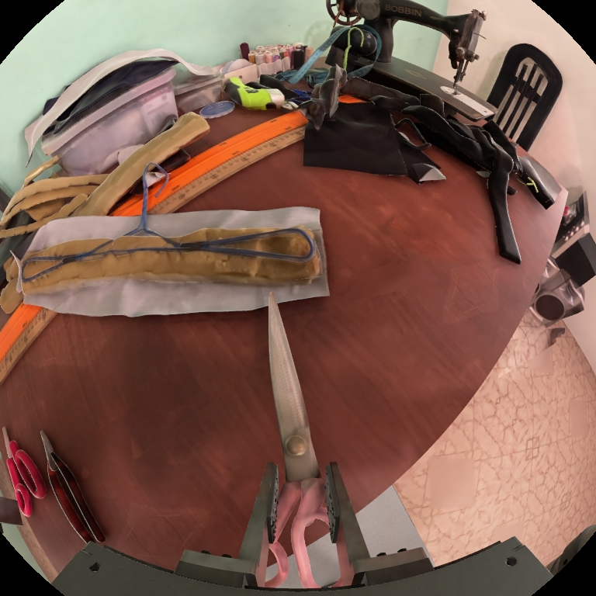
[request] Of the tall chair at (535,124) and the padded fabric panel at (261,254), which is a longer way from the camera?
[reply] The tall chair
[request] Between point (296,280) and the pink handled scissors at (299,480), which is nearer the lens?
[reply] The pink handled scissors at (299,480)
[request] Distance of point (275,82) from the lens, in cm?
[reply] Approx. 40.7 cm
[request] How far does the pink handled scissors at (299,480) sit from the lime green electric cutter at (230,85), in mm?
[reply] Approx. 623 mm
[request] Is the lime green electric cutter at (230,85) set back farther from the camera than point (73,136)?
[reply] Yes
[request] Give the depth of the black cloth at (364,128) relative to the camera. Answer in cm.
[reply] Approx. 35.3 cm
